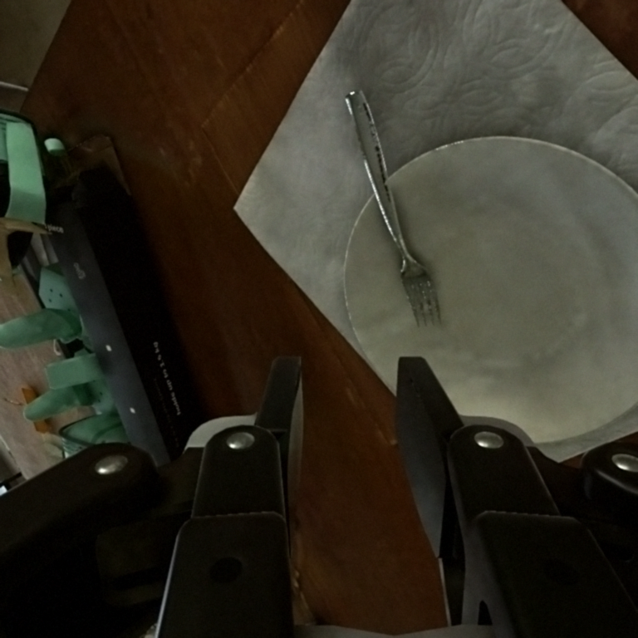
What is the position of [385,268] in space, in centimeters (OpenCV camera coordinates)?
(5.2, -4.0, 37.4)

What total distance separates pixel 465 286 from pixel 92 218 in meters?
0.392

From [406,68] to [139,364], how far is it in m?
0.422

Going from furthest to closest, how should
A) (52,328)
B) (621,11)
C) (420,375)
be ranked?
1. (52,328)
2. (621,11)
3. (420,375)

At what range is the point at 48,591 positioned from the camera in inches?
2.63

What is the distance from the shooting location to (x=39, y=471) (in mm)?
1144

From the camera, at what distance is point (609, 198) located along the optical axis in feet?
0.871

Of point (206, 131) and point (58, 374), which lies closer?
point (206, 131)

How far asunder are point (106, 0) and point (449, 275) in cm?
41.1

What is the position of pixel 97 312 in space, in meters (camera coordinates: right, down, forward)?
(-0.257, -0.007, 0.553)

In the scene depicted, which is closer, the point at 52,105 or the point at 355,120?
the point at 355,120

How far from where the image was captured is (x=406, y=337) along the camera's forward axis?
39.1 centimetres

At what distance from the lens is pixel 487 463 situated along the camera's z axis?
0.068 metres

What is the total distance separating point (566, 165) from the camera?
270 millimetres

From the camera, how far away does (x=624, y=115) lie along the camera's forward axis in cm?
26.8

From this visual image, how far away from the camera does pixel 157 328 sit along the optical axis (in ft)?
1.894

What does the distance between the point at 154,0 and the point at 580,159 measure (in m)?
0.381
